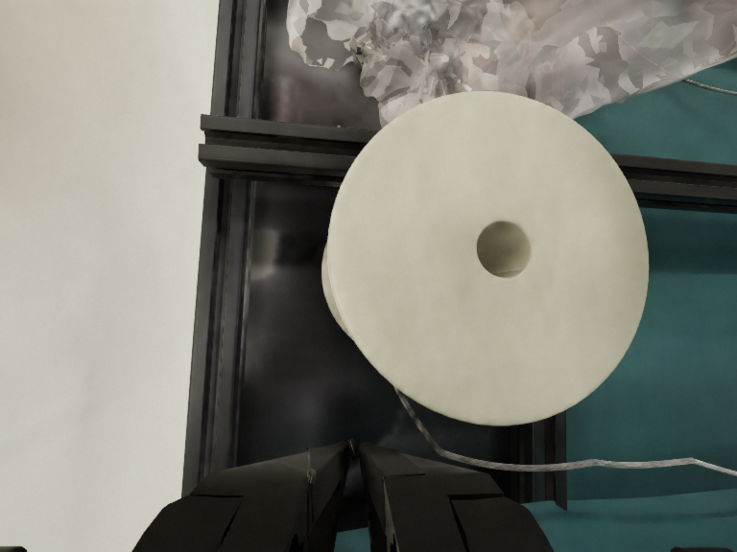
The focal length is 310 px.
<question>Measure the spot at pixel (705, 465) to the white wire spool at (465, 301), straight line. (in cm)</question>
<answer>approximately 12 cm</answer>
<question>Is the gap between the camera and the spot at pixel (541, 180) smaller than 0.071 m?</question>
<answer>no</answer>
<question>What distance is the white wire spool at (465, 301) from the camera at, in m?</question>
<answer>approximately 0.09 m</answer>
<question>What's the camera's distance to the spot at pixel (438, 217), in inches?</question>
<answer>approximately 4 in</answer>
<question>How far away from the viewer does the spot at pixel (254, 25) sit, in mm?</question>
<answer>approximately 152 mm</answer>
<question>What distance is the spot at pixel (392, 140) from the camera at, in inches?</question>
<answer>approximately 3 in</answer>
